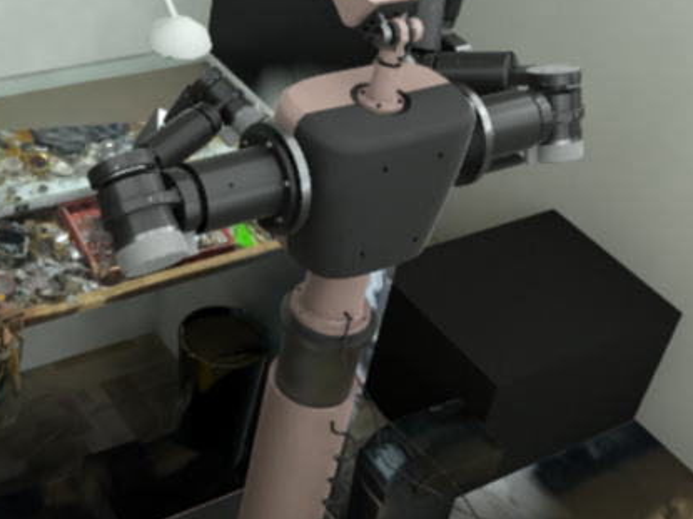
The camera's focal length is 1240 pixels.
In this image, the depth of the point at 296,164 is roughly 1.7 m.
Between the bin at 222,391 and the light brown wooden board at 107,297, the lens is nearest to the light brown wooden board.
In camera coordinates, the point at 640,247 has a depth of 3.4 m.
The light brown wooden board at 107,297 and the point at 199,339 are 0.6 m apart.
